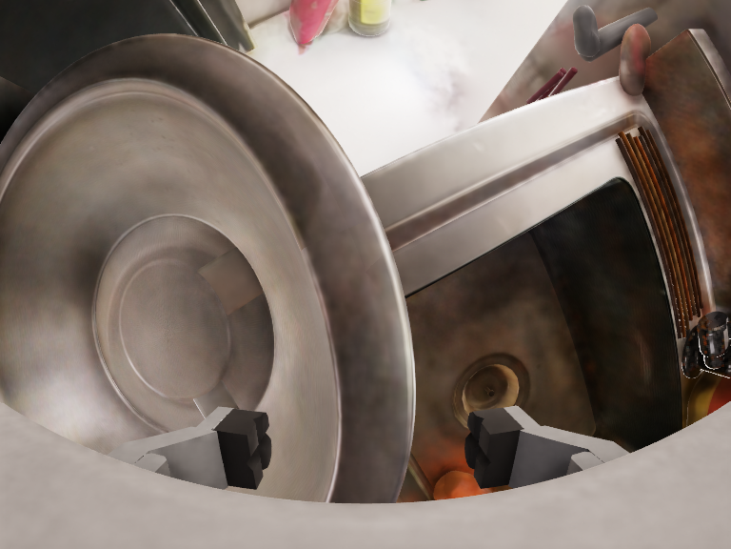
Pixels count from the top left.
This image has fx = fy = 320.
Quick one: depth of the brown chopstick seen at (649, 155)? Answer in millimeters.
Answer:
188 millimeters
At what distance from the camera does the dark tap handle seen at (720, 321) appear? Answer in millimeters.
Answer:
150 millimeters
Is point (517, 132) or point (601, 481) the nearer one?
Answer:
point (601, 481)
Find the depth of point (424, 299). Answer in millimeters.
Answer:
377 millimeters
From this vantage point, how far off is point (245, 69)? Answer in millimeters.
Answer:
87 millimeters
